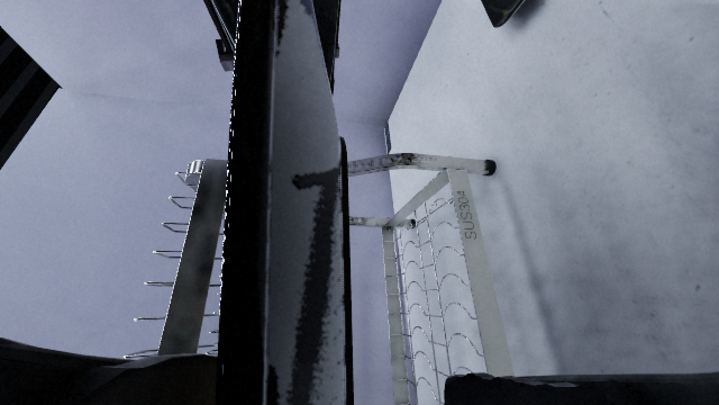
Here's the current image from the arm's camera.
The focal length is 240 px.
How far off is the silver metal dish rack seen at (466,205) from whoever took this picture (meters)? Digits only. 0.302
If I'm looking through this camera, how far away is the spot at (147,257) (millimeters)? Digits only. 574
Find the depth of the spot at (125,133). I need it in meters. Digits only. 0.694
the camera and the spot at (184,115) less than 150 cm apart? Yes.
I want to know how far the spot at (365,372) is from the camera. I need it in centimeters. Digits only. 56.8
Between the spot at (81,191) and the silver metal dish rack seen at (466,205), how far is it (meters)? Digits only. 0.876
